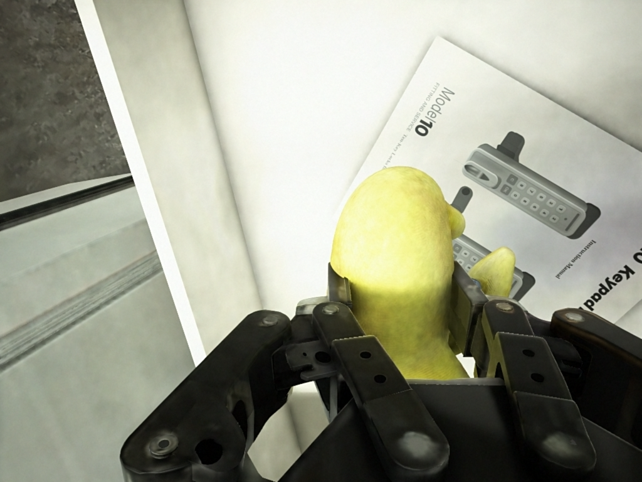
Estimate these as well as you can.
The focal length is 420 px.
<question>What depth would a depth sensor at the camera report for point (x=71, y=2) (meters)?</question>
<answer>Its depth is about 1.174m.</answer>
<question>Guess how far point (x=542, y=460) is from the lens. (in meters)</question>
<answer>Close to 0.072m.</answer>
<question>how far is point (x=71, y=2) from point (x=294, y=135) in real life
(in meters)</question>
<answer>1.235m</answer>
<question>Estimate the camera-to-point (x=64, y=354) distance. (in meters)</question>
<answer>It's 0.336m away.</answer>
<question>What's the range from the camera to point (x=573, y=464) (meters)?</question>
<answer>Estimated at 0.070m.</answer>
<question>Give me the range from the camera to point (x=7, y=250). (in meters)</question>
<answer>About 0.410m.</answer>
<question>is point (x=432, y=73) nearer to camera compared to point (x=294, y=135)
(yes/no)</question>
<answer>yes</answer>
